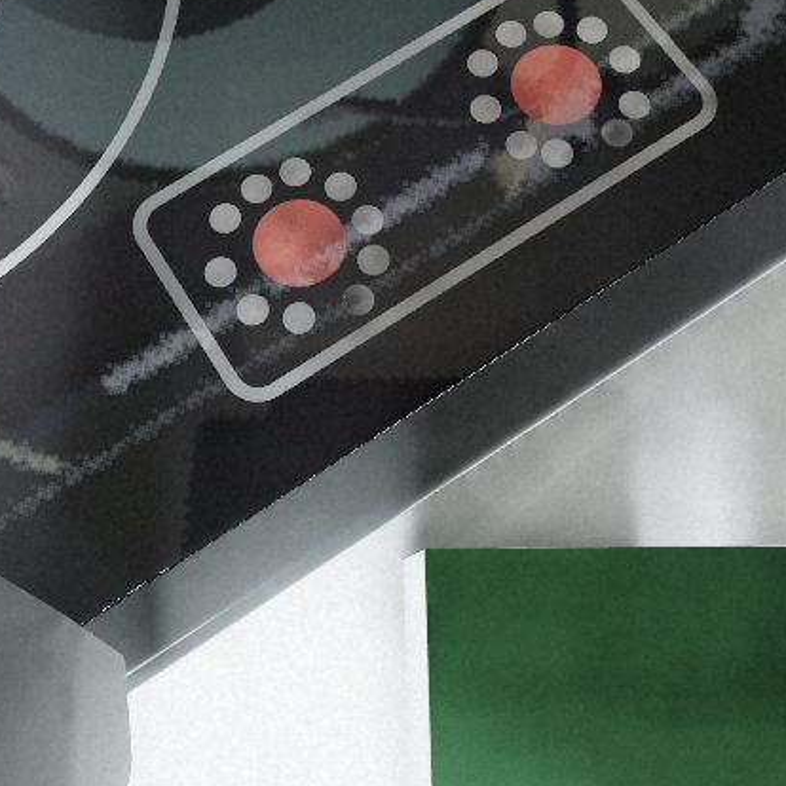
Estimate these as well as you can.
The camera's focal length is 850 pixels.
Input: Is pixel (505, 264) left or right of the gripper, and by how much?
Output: 0.7cm to the right
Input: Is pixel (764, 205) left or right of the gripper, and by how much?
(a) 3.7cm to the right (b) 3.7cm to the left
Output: (a)
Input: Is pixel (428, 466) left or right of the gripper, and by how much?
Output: 0.2cm to the left
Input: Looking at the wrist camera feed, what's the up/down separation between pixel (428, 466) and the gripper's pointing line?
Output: 1.4cm up
